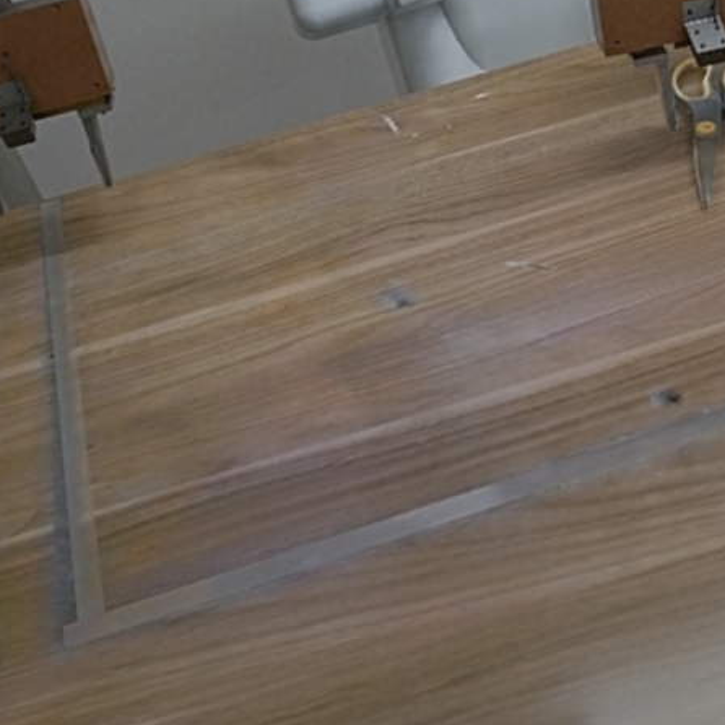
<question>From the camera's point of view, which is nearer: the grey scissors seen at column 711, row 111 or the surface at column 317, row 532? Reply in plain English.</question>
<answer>The surface at column 317, row 532, by the look of it.</answer>
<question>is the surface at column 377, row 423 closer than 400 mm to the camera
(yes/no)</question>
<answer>no</answer>
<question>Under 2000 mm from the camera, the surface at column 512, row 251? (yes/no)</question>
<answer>yes</answer>
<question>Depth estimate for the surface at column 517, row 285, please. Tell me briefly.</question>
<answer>993 mm or so.</answer>
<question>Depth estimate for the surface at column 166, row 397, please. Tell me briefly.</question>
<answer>Depth: 992 mm.</answer>
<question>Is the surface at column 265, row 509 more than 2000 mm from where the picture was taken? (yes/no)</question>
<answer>no</answer>
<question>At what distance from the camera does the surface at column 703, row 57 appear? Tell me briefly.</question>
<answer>974 mm from the camera.</answer>
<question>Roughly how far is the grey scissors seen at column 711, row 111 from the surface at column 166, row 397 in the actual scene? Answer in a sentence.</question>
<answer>That's roughly 506 mm.</answer>
